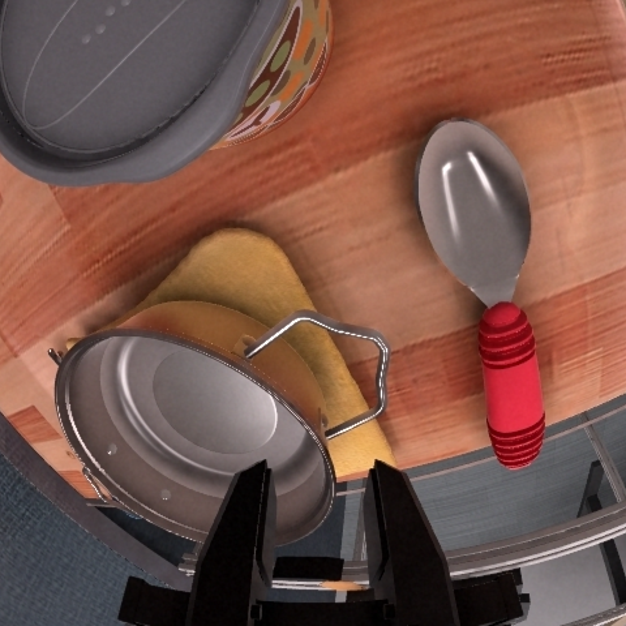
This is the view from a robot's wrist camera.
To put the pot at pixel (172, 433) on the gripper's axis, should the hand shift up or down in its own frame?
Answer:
down
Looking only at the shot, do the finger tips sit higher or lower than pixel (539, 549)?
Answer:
higher
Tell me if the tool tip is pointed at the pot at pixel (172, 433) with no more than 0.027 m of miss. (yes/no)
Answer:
no
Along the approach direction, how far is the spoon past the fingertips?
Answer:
0.031 m
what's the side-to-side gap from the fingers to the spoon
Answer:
right 0.048 m
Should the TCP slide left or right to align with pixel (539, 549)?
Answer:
right
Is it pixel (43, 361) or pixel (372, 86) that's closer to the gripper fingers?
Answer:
pixel (372, 86)
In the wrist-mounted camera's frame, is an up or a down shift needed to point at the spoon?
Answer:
up
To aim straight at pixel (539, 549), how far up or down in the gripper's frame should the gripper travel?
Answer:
down 0.135 m
